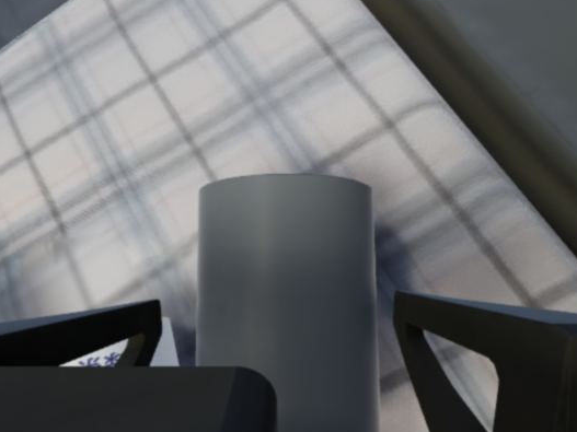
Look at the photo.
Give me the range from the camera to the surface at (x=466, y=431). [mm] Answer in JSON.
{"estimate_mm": 90}
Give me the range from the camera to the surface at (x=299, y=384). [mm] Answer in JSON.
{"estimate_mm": 100}
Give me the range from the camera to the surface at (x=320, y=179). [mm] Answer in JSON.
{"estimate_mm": 108}
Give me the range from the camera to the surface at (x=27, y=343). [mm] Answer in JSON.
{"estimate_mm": 69}
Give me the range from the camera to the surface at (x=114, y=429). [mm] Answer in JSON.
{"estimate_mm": 41}
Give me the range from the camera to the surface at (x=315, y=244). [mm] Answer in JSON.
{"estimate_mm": 106}
